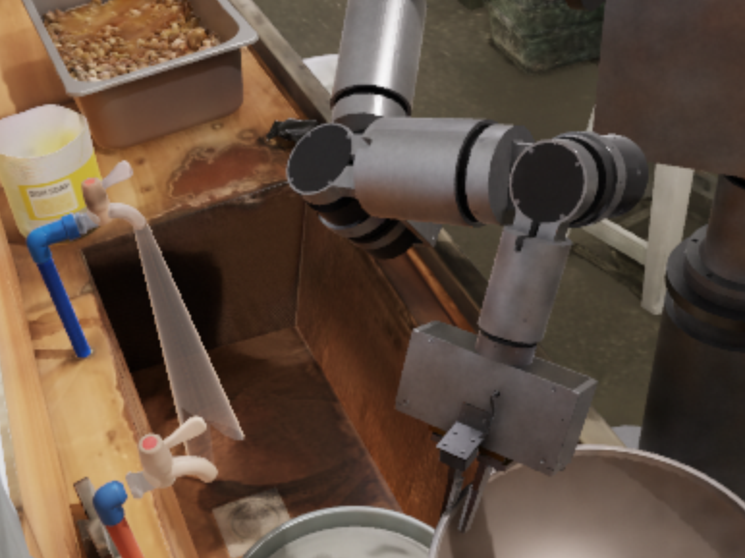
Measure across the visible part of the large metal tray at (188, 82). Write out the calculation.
Physical span ≈ 32.6 cm
Edges: (56, 70), (238, 12)
Apparent span = √((238 − 56)² + (70 − 12)²) = 191 px
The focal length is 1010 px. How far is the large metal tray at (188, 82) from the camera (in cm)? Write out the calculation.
Depth = focal length × physical span ÷ apparent span = 1010 × 32.6 ÷ 191 = 172.4 cm
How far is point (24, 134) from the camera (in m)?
1.569
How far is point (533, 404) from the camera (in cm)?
78.6
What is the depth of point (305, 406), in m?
1.554
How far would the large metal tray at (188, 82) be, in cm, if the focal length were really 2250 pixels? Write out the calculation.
Depth = focal length × physical span ÷ apparent span = 2250 × 32.6 ÷ 191 = 384.0 cm
